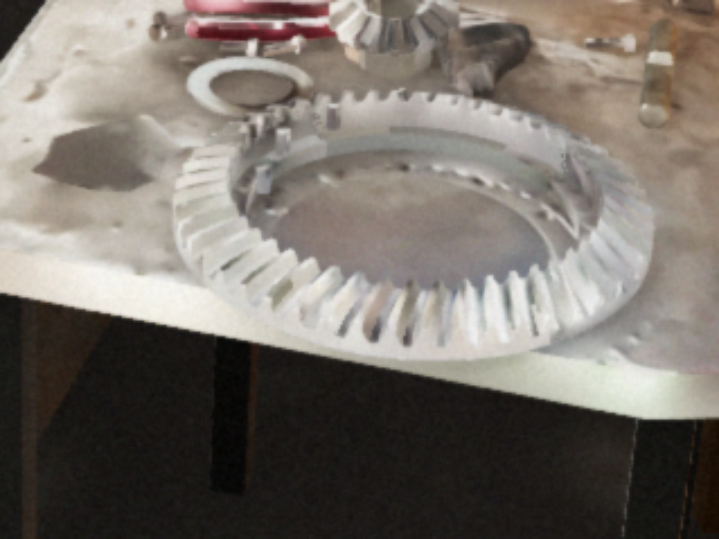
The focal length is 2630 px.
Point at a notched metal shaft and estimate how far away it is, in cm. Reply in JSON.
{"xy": [659, 107], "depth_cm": 172.3}
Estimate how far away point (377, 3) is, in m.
1.788
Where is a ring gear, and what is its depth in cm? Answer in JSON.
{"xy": [598, 260], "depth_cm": 152.2}
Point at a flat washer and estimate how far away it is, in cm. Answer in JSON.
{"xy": [305, 86], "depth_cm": 175.4}
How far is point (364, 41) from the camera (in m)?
1.748
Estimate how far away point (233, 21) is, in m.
1.808
